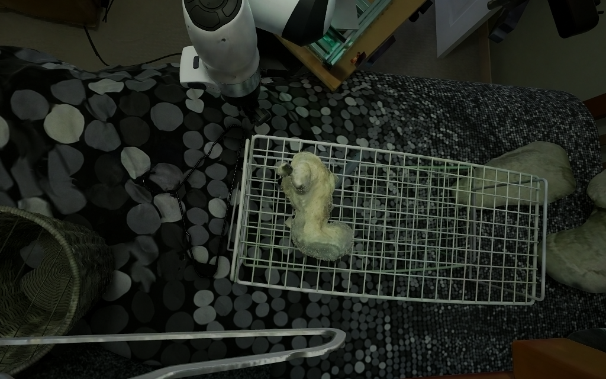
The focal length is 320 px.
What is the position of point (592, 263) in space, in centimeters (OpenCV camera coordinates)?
(80.9, 20.6, 88.3)

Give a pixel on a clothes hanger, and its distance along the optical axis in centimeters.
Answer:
(255, 360), 26.9 centimeters

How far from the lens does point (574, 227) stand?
3.401ft

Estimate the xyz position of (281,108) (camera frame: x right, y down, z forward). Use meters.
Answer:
(-0.061, -0.233, 0.911)

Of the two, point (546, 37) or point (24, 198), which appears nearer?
point (24, 198)

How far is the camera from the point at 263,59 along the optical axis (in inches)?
21.40

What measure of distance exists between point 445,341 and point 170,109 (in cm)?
101.3

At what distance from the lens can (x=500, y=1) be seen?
0.497m

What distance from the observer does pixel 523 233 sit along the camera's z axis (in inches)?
39.50

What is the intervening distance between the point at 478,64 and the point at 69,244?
7.255 feet

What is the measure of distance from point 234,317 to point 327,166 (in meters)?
0.479

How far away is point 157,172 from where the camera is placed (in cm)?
83.4

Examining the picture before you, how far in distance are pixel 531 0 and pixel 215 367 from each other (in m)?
2.134

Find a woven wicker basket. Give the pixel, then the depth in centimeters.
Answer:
(90, 264), 61.0 centimeters

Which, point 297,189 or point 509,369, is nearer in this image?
point 297,189

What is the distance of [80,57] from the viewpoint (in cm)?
157.1

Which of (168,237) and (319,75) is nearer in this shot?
(168,237)

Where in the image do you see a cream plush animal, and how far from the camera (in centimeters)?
(316, 197), 47.0 centimeters

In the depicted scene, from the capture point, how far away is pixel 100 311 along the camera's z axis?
0.772m

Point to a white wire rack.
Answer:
[247,178]

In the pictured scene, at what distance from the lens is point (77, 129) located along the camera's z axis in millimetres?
796
